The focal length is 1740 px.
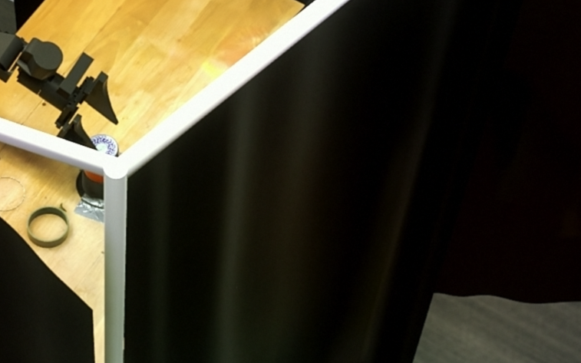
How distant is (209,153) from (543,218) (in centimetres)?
195.8

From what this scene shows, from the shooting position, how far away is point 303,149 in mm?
2619

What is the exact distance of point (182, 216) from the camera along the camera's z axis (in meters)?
2.33

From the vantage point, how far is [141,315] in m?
2.45

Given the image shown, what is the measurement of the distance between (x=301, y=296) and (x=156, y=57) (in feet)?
2.56

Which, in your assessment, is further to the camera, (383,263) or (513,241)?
(513,241)

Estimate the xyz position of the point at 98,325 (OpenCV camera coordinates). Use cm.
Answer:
(-36.6, 27.4, 332.5)

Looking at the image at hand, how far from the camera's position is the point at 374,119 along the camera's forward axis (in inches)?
107.95

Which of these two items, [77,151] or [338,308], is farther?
[338,308]

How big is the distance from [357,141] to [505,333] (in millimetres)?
1692

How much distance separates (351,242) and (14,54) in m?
0.73

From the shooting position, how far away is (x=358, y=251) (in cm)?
312.6

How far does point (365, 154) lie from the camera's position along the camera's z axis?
2.83 metres

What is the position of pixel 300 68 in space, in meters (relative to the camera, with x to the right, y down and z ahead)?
(0.014, -0.153, 2.361)

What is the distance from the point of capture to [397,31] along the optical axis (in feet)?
8.37

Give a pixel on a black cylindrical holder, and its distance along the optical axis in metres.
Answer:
[83, 183], 3.460 metres

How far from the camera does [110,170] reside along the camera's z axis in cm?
202.9

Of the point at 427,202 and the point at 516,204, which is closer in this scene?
the point at 427,202

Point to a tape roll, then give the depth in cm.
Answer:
(50, 211), 343.7 cm
